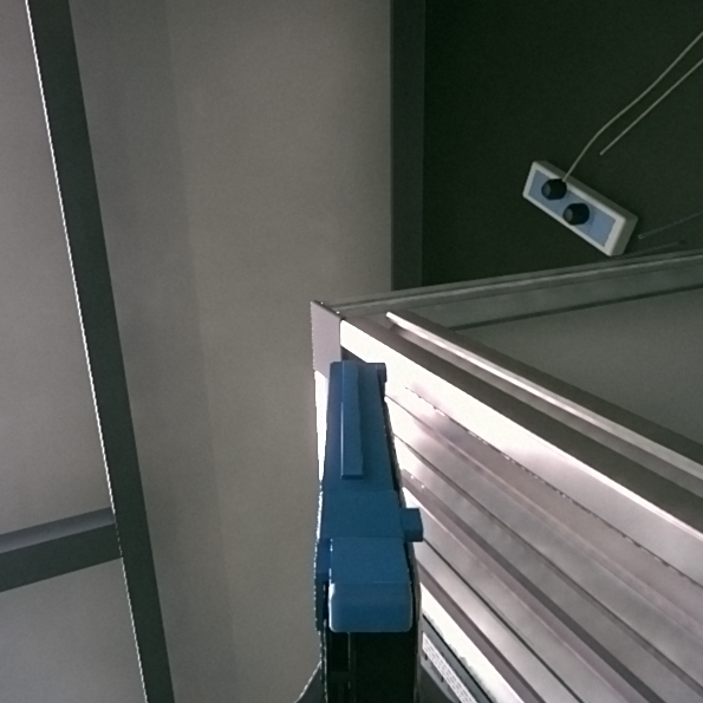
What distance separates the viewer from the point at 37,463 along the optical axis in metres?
1.448

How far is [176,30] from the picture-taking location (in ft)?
4.342

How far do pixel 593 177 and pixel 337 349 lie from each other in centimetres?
101.0

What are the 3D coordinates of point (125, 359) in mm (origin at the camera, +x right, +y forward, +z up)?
(-531, 1471, -19)

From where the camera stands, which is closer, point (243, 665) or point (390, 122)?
point (390, 122)

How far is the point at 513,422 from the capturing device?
201mm

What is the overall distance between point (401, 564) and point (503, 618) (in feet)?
0.384

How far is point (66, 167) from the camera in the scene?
1.216m

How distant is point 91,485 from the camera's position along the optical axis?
152.0 cm

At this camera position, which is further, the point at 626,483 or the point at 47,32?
the point at 47,32

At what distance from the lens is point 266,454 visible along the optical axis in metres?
1.714

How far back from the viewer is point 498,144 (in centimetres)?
138.5

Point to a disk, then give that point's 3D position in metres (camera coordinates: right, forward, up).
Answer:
[360, 531], at (0.002, 0.142, -0.041)

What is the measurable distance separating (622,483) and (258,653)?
6.497ft

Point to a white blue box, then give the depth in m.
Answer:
(613, 232), 1.101 m

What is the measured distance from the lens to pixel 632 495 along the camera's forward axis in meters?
0.161

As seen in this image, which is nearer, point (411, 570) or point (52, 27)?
point (411, 570)

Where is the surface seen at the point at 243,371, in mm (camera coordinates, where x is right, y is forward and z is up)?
(-277, 1615, -52)

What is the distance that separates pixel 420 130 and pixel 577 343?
4.672 ft
